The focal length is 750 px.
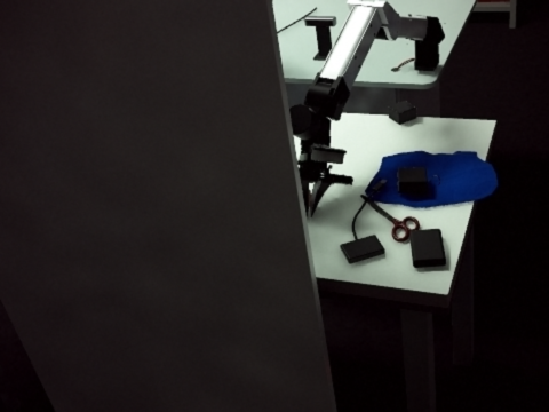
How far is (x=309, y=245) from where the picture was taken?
1325mm

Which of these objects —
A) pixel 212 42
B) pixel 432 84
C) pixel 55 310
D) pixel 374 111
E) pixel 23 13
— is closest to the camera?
pixel 212 42

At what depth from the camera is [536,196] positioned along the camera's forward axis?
8.846 feet

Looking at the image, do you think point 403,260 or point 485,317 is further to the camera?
point 485,317

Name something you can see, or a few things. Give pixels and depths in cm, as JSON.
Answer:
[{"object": "red handled scissors", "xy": [398, 226], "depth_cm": 144.7}, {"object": "blue cloth", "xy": [454, 174], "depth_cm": 155.5}, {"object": "black box", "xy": [402, 109], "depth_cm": 176.9}, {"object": "black rounded rectangular block", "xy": [423, 242], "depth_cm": 137.9}]

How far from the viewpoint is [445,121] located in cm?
175.4

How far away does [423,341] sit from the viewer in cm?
141.0

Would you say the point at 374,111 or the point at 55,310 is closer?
the point at 55,310

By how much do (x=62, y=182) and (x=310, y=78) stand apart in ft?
2.740

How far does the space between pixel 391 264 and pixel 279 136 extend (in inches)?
13.78

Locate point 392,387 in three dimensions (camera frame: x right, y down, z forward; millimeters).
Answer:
(330, 506, 2092)

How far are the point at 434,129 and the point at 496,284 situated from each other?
827 mm

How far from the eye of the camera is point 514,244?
8.212 ft

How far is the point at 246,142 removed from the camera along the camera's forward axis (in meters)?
1.221

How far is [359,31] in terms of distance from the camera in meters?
1.568

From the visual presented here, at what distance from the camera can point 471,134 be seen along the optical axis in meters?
1.691

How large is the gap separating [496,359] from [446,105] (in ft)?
4.929

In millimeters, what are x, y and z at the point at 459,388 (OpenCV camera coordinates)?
(507, 500, 2053)
